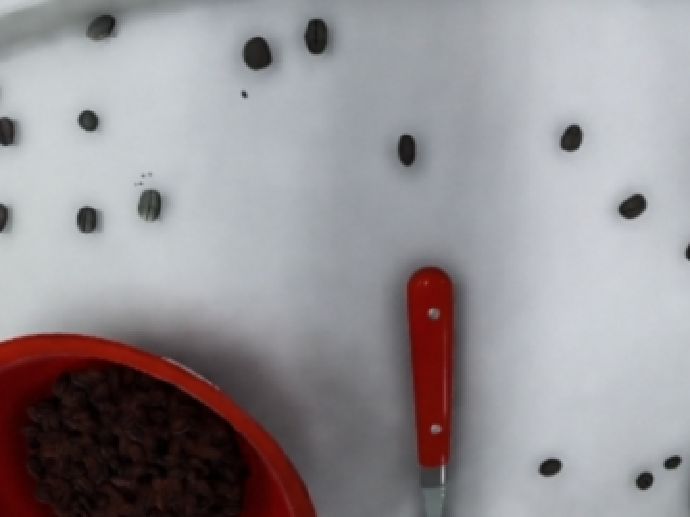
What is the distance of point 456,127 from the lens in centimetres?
20.3

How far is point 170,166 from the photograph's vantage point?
20.4 centimetres

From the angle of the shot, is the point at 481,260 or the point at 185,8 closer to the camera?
the point at 185,8

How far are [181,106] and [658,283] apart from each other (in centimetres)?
20.6

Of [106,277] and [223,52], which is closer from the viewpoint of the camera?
[223,52]

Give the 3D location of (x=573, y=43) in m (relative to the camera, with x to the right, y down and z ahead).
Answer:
(0.087, -0.083, 0.195)

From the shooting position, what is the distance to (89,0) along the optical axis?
0.563ft

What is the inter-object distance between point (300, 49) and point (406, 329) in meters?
0.114

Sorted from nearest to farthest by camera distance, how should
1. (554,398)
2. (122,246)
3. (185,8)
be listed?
(185,8)
(122,246)
(554,398)

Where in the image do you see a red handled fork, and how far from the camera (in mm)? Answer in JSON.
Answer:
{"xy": [431, 425], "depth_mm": 221}

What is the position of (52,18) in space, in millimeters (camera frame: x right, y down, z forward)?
(-105, -90, 176)

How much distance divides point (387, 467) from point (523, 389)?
0.227ft

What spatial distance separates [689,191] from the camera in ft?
0.687

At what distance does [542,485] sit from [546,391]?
0.171ft

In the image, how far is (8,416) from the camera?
0.206 metres

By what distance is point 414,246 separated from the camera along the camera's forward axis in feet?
0.702

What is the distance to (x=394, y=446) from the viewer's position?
236mm

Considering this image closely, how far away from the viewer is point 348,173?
0.207m
